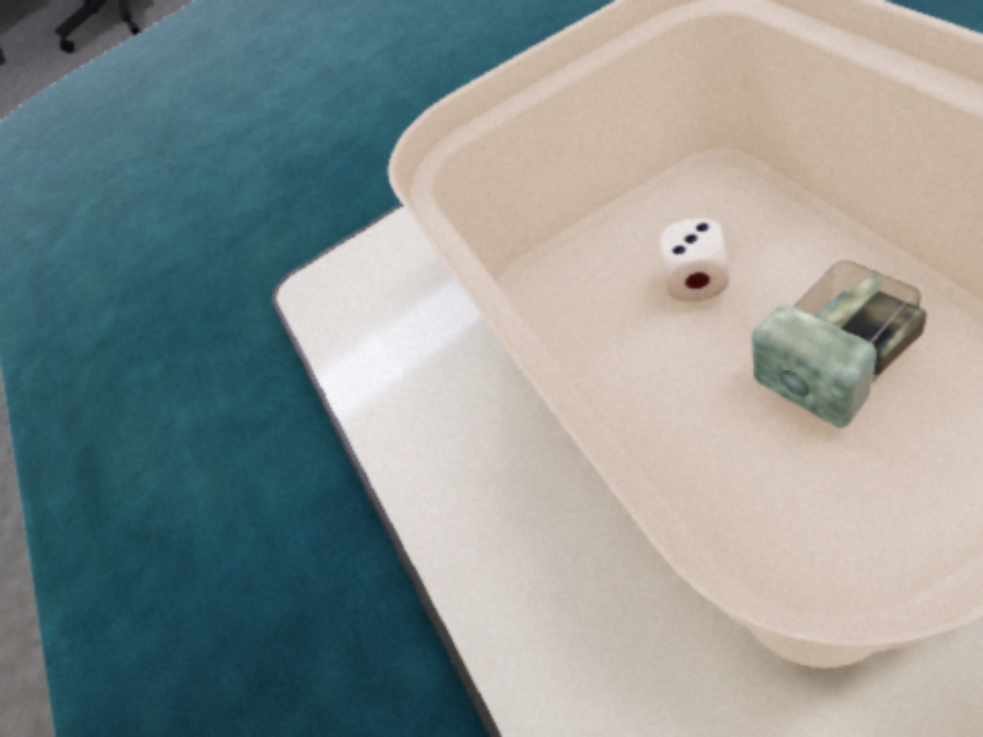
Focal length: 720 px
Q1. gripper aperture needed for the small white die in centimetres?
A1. 1.7 cm

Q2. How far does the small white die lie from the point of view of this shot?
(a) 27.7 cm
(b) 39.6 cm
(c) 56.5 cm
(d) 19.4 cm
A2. (d) 19.4 cm

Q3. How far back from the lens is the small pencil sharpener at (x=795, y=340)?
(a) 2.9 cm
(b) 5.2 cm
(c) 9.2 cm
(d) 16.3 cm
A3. (d) 16.3 cm

